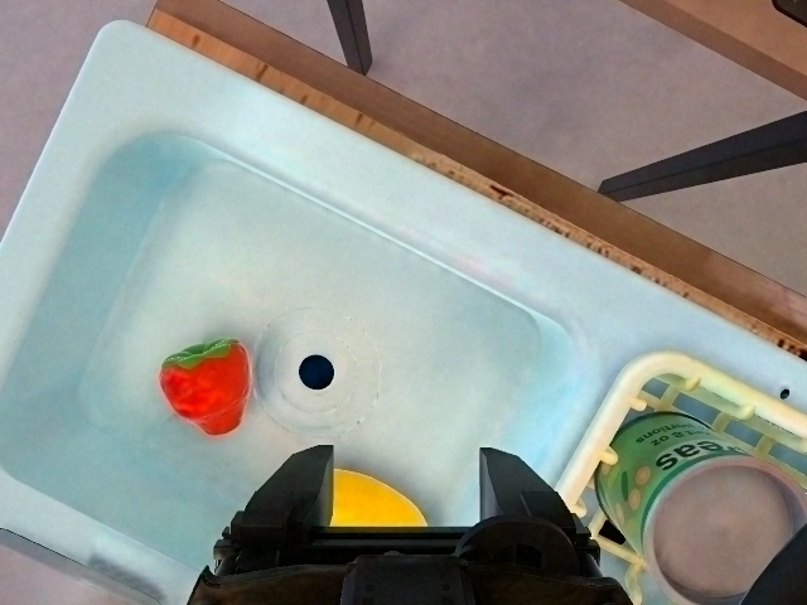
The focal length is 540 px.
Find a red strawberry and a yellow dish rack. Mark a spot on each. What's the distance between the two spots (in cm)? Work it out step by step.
Red strawberry: pixel (191, 374), depth ≈ 23.4 cm
Yellow dish rack: pixel (590, 451), depth ≈ 21.1 cm
Offset across the image ≈ 16.6 cm
Depth offset = 23.4 - 21.1 = 2.3 cm
Straight-line distance = √(offset across the image² + depth offset²) = √(16.6² + 2.3²) = 16.8 cm
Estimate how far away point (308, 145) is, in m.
0.207
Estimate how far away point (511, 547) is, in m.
0.139
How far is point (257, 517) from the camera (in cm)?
13.8
